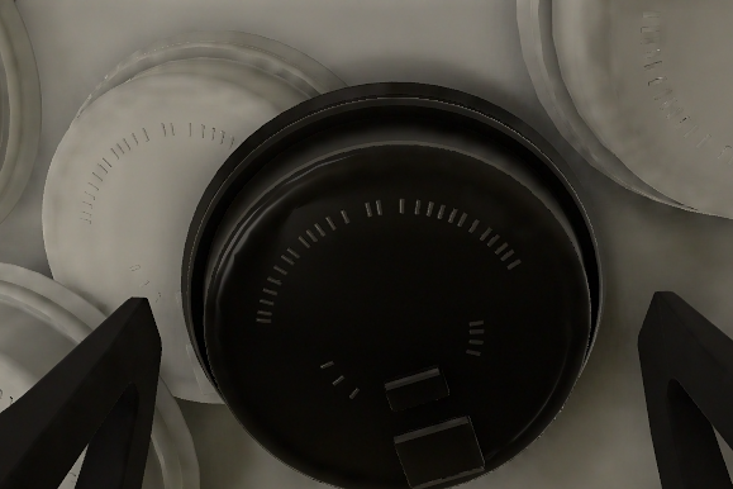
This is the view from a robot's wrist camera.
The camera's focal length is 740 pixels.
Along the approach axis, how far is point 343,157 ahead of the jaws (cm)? The forward distance from the fingertips along the gripper's pointing direction to point 343,157 is 1.0 cm.
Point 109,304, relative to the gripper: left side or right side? The side of the gripper that point 109,304 is on is the left.
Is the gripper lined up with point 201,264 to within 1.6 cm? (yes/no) no
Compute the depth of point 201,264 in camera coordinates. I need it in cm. Point 201,264 has a depth from the camera of 13.9 cm.
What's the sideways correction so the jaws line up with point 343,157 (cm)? Taken left-right from the claw, point 343,157 is located 0.9 cm left.
